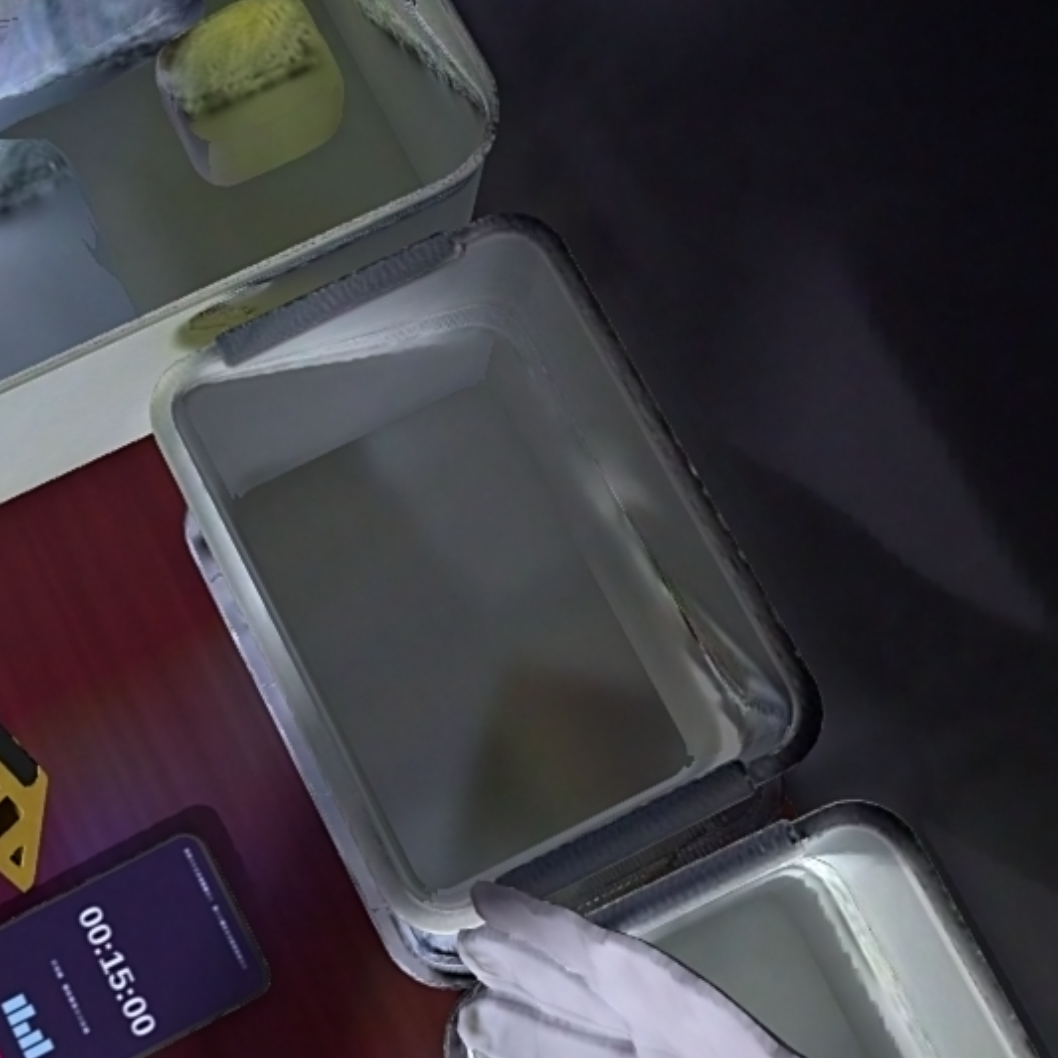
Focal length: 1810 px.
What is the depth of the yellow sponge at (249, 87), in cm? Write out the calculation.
Real size ≈ 7.7 cm
Edge pixels: (173, 126), (328, 48)
Apparent size = sqrt((328 - 173)^2 + (126 - 48)^2) = 174 px
Distance from the camera = focal length * real size / apparent size = 1810 * 7.7 / 174 = 80.1 cm
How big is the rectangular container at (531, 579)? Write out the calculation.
Real size ≈ 23.4 cm
Edge pixels: (342, 276), (632, 855)
Apparent size = sqrt((632 - 342)^2 + (855 - 276)^2) = 648 px
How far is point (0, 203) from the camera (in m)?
0.761
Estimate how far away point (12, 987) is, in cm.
73.5
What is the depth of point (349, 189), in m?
0.820
